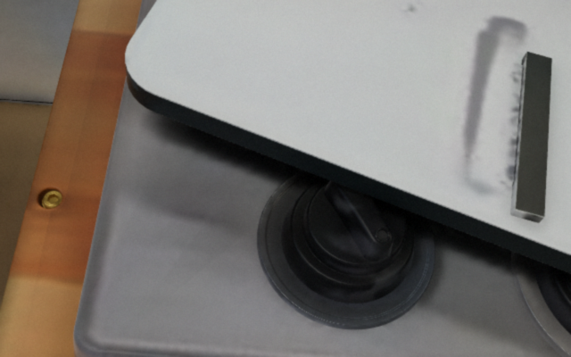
**Next, the distance between the surface at (52,322) and the surface at (364,115). (in cm)**
9.9 centimetres.

**Give me the depth of the surface at (428,168). (in cm)**
17.9 centimetres.

**How far is it from the surface at (466,84) over to the surface at (201,295)? (in cm)**
9.0 centimetres.

**how far away is the surface at (466,84) from the camera in this shot
(in cm)**
19.5 centimetres.

**Please report the distance between the lens and the surface at (114,150). (in cm)**
20.8 centimetres.

**Camera distance of the surface at (156,149)? (in cm)**
21.0 centimetres.

**Along the viewing direction, how far away is the surface at (201,295)? (in cm)**
18.9 centimetres.

**How far from the camera would you say the surface at (52,322) is? (in cm)**
19.4 centimetres.

